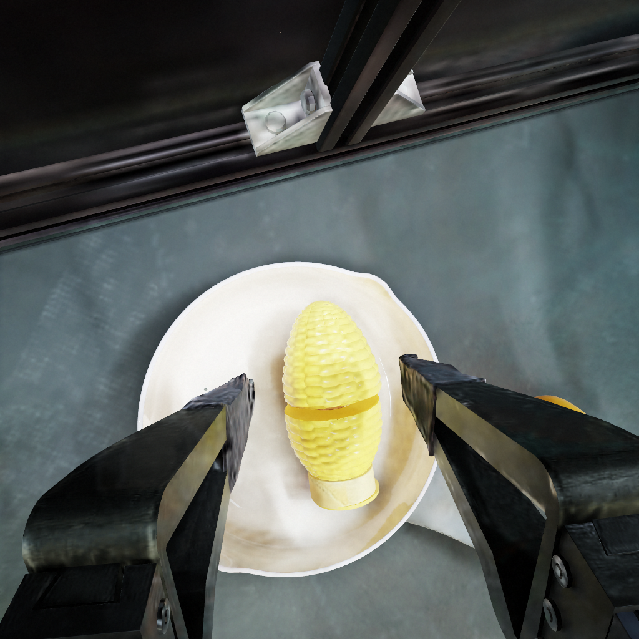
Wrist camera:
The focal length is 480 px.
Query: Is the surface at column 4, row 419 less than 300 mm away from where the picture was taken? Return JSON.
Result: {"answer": true}
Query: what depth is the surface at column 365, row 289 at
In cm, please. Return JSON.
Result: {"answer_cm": 19.5}
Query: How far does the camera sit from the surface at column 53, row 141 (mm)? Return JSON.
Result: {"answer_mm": 177}
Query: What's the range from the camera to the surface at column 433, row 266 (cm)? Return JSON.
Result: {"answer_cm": 22.9}
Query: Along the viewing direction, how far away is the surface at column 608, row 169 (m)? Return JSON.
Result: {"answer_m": 0.254}
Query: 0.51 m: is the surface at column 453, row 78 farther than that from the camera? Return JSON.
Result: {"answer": false}
